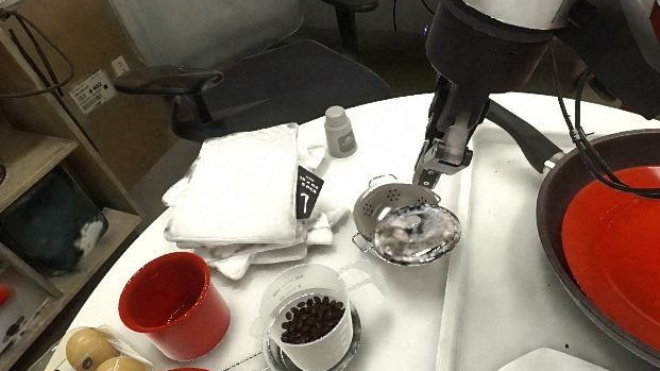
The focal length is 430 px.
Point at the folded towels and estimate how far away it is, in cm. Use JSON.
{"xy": [242, 186], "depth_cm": 53.0}
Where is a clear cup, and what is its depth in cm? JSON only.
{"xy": [357, 272], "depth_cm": 41.3}
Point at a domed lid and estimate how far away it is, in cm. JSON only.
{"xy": [398, 237], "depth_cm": 45.2}
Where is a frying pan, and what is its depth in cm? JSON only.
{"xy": [562, 183], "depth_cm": 51.1}
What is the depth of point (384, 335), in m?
0.446
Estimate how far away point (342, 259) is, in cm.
51.9
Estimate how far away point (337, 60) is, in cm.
126.6
